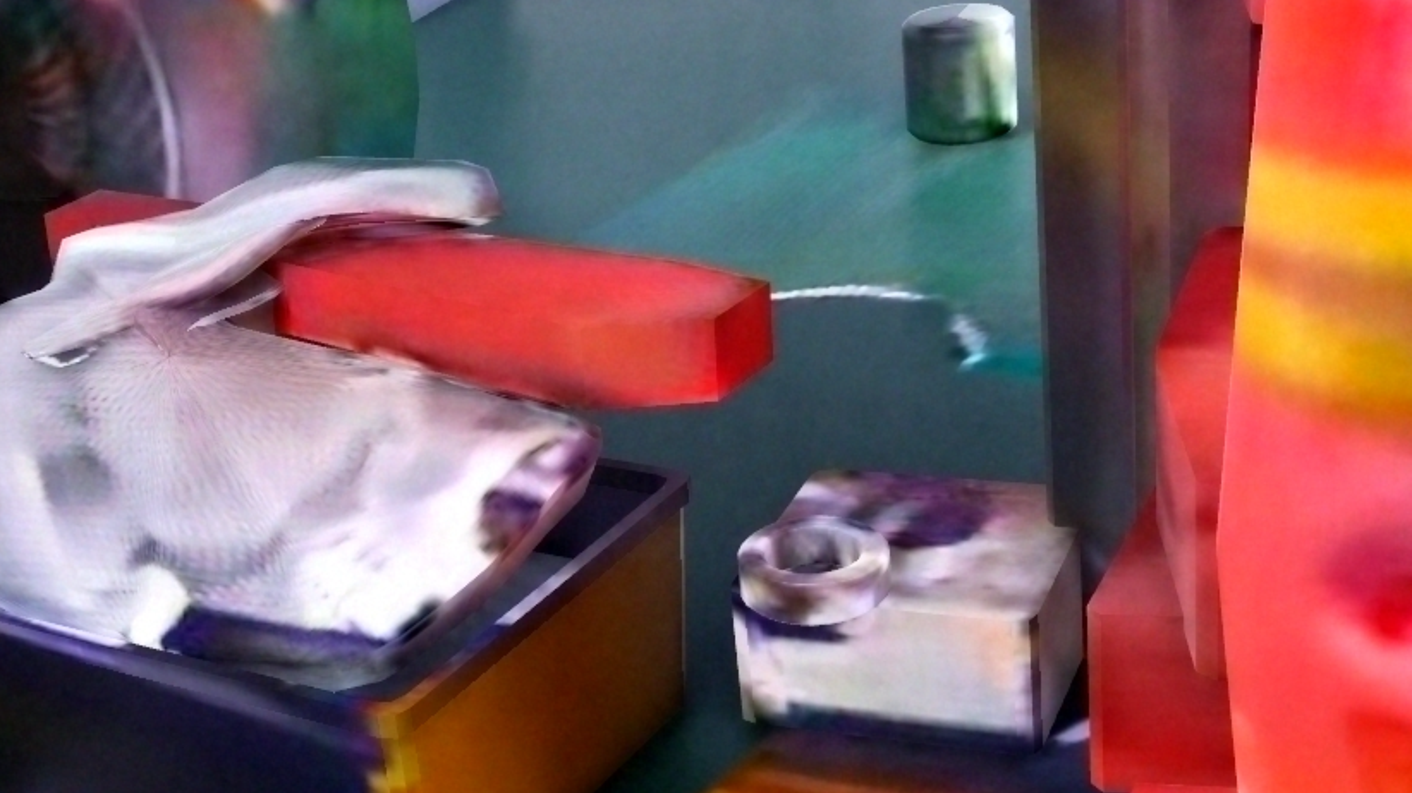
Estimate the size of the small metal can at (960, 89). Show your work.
Physical span ≈ 7.2 cm
Edges: (957, 3), (962, 145)
Apparent span = √((962 - 957)² + (145 - 3)²) = 142 px
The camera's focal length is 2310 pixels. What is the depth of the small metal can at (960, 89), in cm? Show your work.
Depth = focal length · physical span / apparent span = 2310 · 7.2 / 142 = 117.1 cm
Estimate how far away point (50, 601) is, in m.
0.651
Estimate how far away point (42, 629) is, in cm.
60.0
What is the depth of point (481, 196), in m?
0.681
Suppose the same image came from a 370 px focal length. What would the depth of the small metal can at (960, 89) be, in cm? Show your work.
Depth = focal length · physical span / apparent span = 370 · 7.2 / 142 = 18.8 cm
